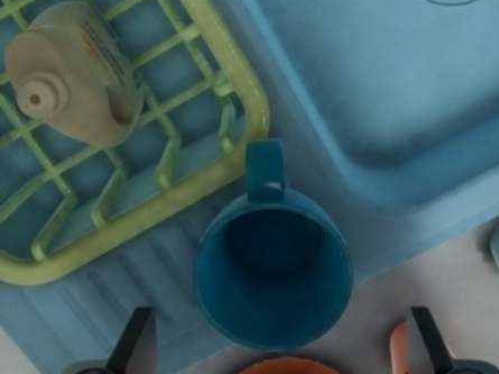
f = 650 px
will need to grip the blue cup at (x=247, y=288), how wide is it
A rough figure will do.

6cm

